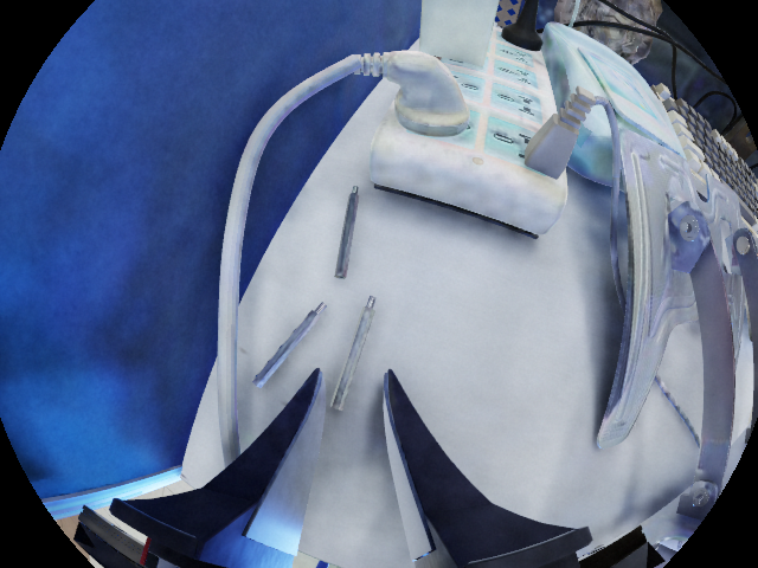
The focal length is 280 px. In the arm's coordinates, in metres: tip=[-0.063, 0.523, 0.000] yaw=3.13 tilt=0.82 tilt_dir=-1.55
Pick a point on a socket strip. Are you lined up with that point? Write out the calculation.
Socket strip: at (513, 157)
Spot straight below the gripper: (354, 380)
Error right in the picture ≈ 0.072 m
Error up in the picture ≈ 0.089 m
Picture right, in the arm's axes = (cos(yaw), sin(yaw)) = (cos(3.13), sin(3.13)) = (-1.000, 0.012)
Picture up, in the arm's axes = (-sin(yaw), cos(yaw)) = (-0.012, -1.000)
Move = error right · picture right + error up · picture up = 0.072 · (-1.000, 0.012) + 0.089 · (-0.012, -1.000) = (-0.073, -0.088) m
Goal = tip + move = (-0.063, 0.523) + (-0.073, -0.088) = (-0.136, 0.435) m
Length of the move = √((-0.073)² + (-0.088)²) = 0.114 m
Lined up (within 0.02 m)? 0.114 ≥ 0.02, so no
